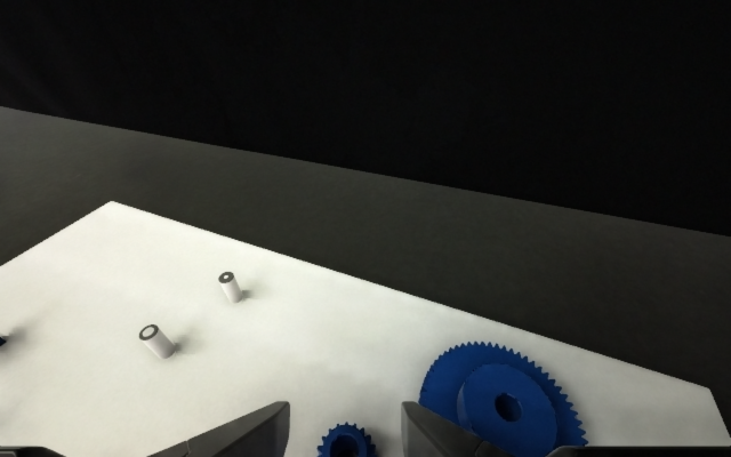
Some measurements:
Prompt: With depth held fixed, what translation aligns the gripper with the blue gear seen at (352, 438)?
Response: 1 millimeter right, 13 millimeters down

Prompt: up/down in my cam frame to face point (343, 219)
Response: Up

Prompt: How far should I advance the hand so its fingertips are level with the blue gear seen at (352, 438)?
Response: Approx. 16 millimeters

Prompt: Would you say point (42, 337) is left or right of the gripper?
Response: Left

